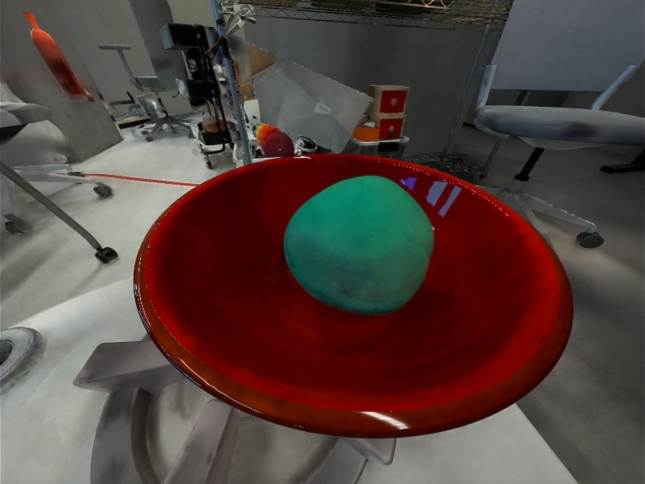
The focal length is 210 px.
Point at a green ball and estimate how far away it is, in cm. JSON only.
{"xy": [374, 219], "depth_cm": 7.3}
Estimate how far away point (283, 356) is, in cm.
8.1
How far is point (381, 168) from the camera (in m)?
0.150
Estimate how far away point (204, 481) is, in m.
0.066
